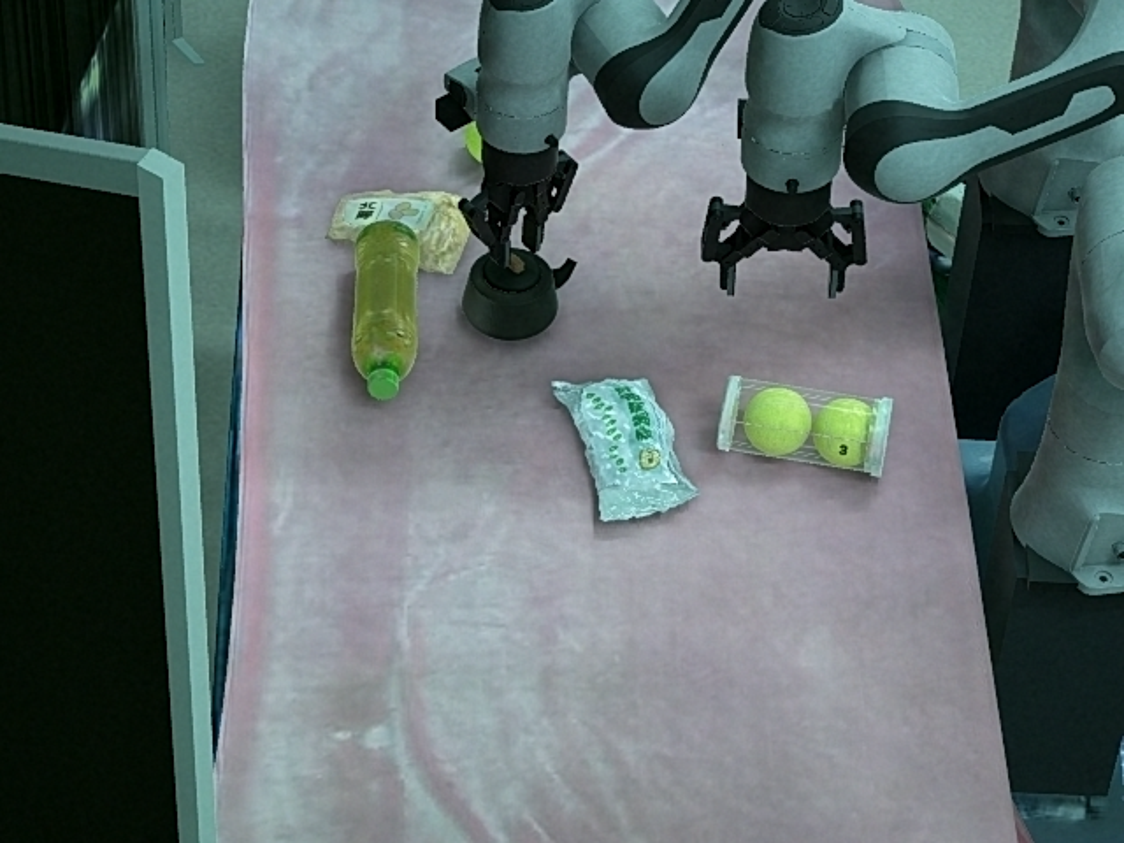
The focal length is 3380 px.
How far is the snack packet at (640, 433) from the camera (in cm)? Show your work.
Physical span ~ 9.2 cm
Endpoints: (586, 454), (670, 423)
Span in pixels = sqrt((670 - 586)**2 + (454 - 423)**2) = 90 px
Distance from the camera = focal length * physical span / span in pixels = 3380 * 9.2 / 90 = 345.5 cm
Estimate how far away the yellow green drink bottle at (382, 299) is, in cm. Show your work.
Physical span ~ 6.1 cm
Endpoints: (355, 299), (416, 301)
Span in pixels = sqrt((416 - 355)**2 + (301 - 299)**2) = 61 px
Distance from the camera = focal length * physical span / span in pixels = 3380 * 6.1 / 61 = 338.0 cm
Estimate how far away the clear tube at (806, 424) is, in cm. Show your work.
Physical span ~ 15.3 cm
Endpoints: (720, 411), (876, 436)
Span in pixels = sqrt((876 - 720)**2 + (436 - 411)**2) = 158 px
Distance from the camera = focal length * physical span / span in pixels = 3380 * 15.3 / 158 = 327.3 cm
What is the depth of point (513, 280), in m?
3.392
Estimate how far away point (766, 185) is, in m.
2.920
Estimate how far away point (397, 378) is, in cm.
332.1
